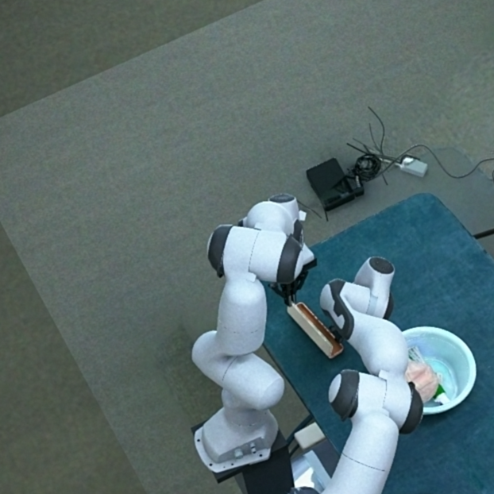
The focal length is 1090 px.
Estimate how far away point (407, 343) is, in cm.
300.0
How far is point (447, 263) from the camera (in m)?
3.212
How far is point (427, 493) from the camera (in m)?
2.817
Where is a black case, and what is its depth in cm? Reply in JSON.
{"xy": [341, 191], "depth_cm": 430.5}
